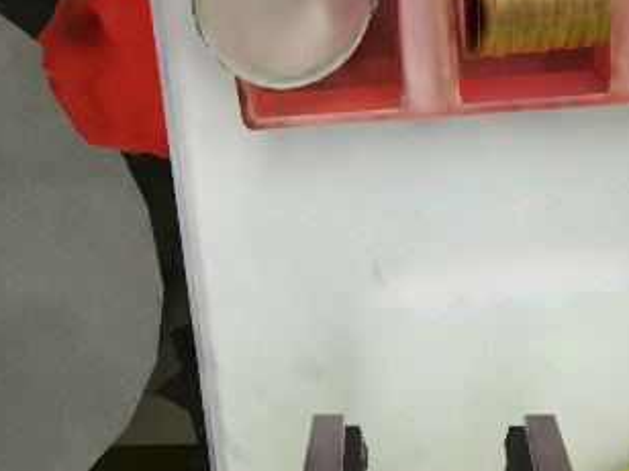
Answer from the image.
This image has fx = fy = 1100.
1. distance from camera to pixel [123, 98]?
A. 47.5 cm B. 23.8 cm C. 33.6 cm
A. 47.5 cm
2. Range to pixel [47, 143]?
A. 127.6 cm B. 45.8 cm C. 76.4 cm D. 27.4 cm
C. 76.4 cm
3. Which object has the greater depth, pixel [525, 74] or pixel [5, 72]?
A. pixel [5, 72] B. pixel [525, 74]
A. pixel [5, 72]
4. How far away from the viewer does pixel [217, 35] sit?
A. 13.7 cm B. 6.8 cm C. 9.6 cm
A. 13.7 cm
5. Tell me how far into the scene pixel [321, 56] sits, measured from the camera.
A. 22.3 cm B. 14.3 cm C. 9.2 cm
B. 14.3 cm
